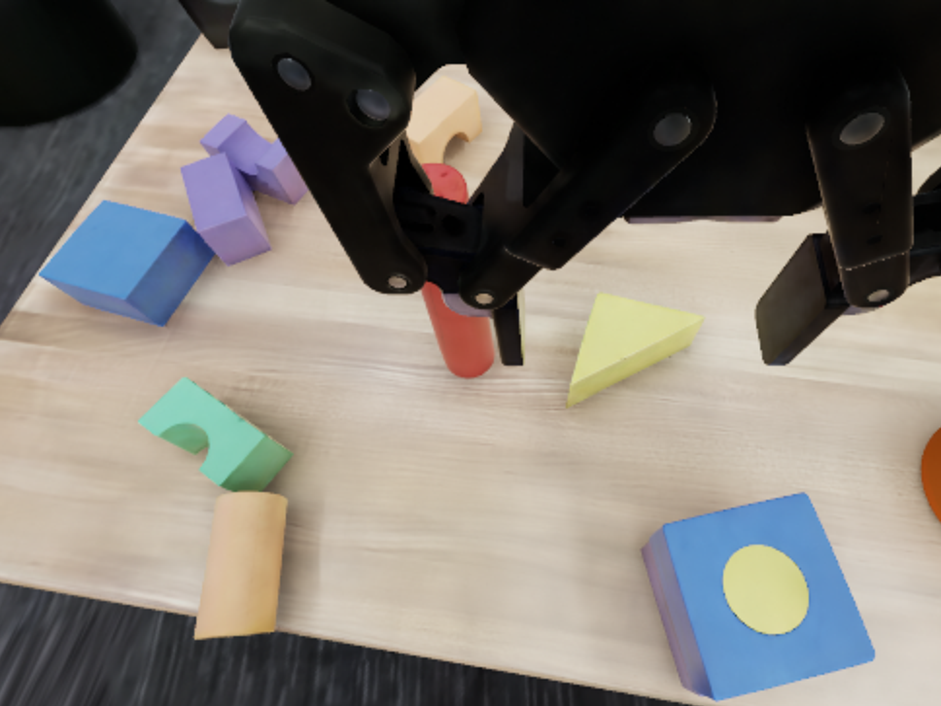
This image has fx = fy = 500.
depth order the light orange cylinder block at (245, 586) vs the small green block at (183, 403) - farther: The small green block.
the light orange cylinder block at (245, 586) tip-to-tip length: 75 millimetres.
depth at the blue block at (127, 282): 355 millimetres.
